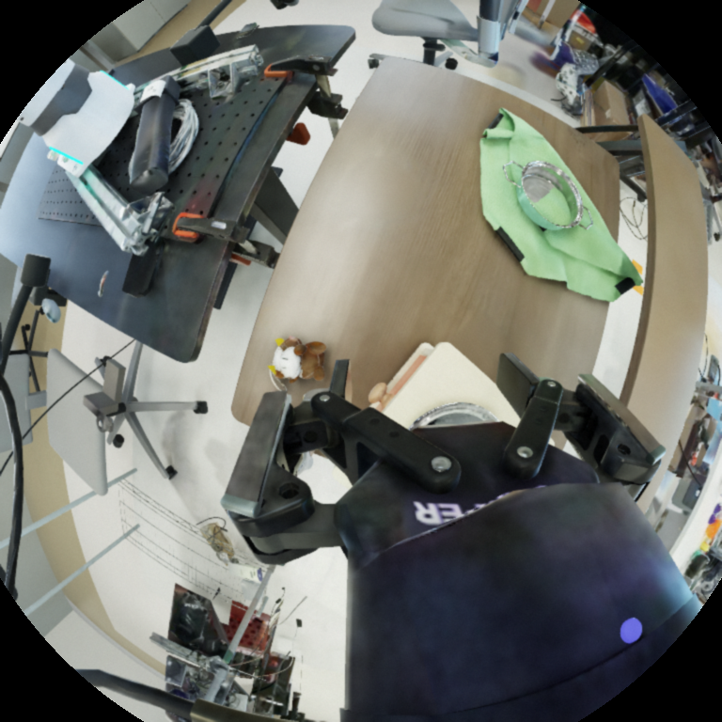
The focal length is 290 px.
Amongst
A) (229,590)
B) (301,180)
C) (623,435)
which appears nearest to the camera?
(623,435)

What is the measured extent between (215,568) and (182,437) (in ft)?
2.674

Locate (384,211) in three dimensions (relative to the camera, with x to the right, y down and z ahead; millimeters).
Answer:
(29, -180, 318)

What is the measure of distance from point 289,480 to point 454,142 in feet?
1.409

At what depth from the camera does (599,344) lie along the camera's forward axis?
31.3cm

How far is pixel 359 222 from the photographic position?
0.321 meters

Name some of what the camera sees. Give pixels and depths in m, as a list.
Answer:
- black cylinder (156, 160): 0.222 m
- silver pot (547, 179): 0.291 m

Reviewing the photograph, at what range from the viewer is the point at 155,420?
1.143 meters

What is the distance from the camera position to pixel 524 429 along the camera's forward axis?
8.0cm

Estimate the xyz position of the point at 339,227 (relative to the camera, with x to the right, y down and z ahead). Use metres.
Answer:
(-0.025, -0.160, 0.323)

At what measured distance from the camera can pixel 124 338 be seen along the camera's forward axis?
112.8 cm

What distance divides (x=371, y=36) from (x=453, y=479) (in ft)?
6.758

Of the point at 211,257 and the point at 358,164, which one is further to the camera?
the point at 358,164

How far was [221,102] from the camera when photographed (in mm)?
262

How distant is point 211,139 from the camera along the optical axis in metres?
0.268

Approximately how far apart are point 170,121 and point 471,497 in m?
0.493

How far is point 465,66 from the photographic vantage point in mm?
885
